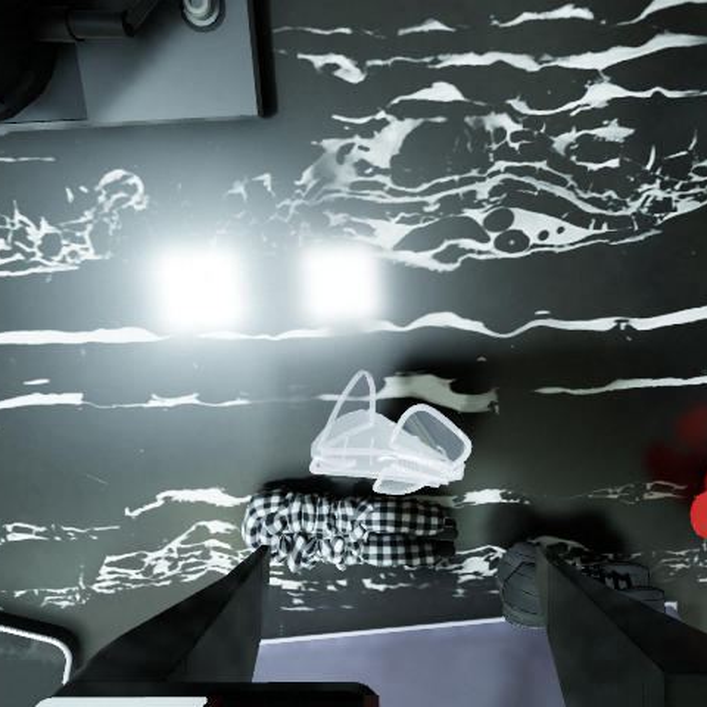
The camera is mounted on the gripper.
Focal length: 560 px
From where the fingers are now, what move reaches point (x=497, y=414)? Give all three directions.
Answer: Right: 4.6 centimetres, up: 4.9 centimetres and forward: 7.2 centimetres.
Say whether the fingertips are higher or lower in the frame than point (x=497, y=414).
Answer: Lower.
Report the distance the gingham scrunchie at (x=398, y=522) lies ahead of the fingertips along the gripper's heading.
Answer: Approx. 6.4 centimetres.
